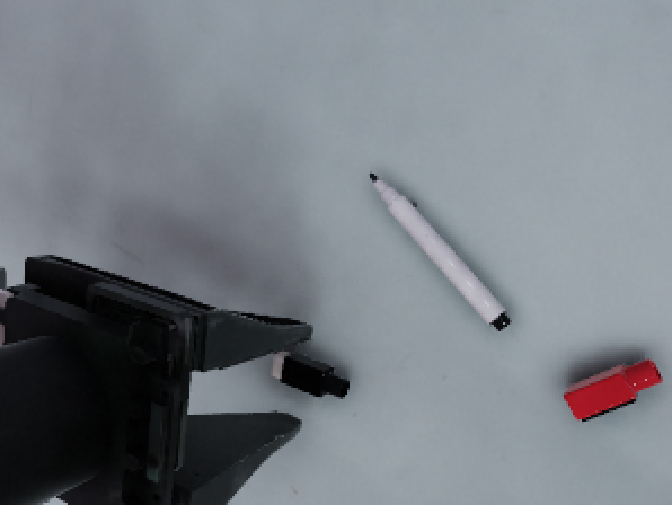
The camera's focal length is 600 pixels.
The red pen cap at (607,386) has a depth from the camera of 22.1 cm.
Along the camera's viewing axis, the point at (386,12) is 26.6 cm out.
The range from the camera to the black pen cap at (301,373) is 29.1 cm.
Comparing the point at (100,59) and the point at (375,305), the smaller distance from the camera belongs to the point at (375,305).
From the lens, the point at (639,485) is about 23.1 cm away.
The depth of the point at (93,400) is 21.1 cm.
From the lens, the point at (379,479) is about 28.9 cm away.
